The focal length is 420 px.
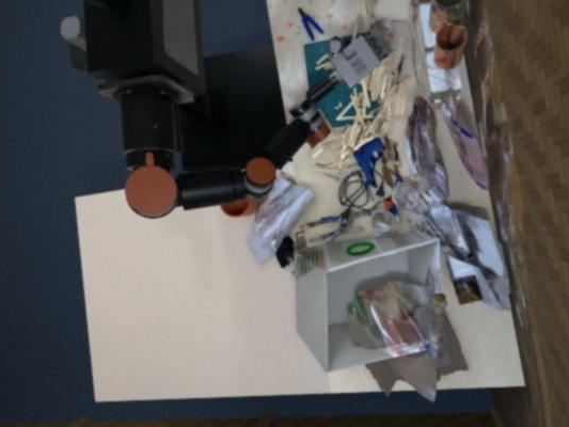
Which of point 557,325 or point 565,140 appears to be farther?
point 557,325

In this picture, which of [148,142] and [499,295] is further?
[499,295]

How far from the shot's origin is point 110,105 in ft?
8.318

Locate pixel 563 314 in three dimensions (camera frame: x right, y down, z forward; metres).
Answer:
(0.576, 0.209, 0.855)

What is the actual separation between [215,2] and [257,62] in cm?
73.0

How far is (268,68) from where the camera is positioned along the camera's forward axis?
1898 mm

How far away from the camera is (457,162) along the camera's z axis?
1.338 m

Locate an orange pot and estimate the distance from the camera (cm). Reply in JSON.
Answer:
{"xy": [452, 36], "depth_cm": 114.3}

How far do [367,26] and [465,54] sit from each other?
33.6 cm

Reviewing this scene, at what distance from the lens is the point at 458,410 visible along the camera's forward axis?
200.8cm

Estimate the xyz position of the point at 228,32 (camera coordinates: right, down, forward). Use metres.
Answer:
(-0.306, -1.003, 2.349)

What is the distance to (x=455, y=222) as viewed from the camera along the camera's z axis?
4.293 ft

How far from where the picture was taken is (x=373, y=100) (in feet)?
4.595

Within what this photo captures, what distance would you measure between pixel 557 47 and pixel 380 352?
3.038 feet

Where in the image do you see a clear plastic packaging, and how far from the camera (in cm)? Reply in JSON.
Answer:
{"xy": [423, 138], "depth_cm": 119.6}

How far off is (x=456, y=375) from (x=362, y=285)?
1.327ft

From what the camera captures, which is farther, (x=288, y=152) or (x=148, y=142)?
(x=288, y=152)

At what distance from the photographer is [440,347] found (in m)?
1.193

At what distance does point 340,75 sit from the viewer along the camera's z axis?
1.239 meters

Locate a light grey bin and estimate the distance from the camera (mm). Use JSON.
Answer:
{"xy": [400, 296], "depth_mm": 1265}
